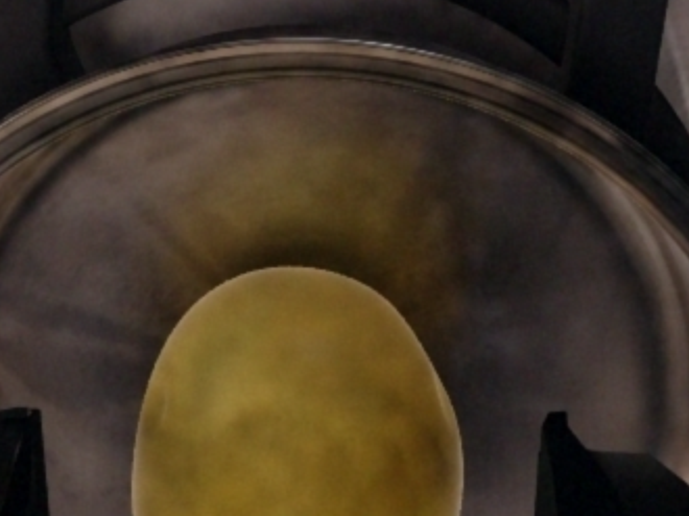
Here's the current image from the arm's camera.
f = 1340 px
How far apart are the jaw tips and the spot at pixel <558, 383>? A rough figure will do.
0.04 metres
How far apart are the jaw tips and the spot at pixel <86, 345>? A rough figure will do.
0.04 metres
